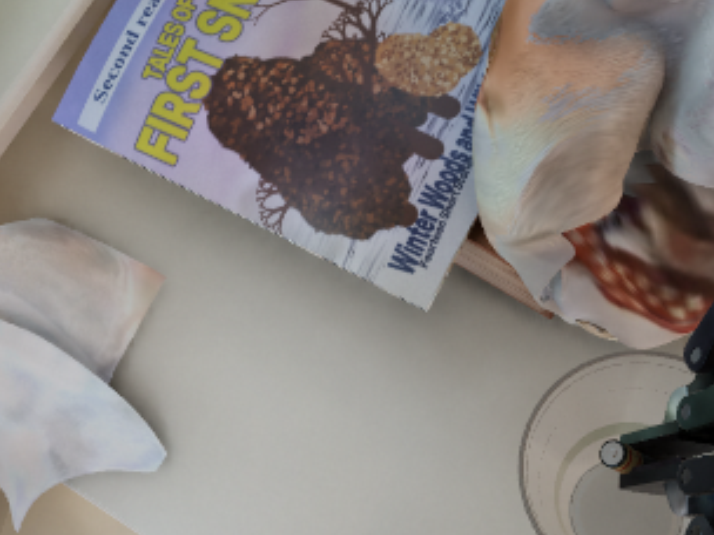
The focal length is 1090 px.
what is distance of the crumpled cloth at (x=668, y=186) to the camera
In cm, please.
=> 48.9
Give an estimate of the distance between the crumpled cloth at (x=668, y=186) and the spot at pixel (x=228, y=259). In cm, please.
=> 23.2
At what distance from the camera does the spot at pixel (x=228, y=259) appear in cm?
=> 58.8
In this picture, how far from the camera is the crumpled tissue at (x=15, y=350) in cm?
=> 54.6
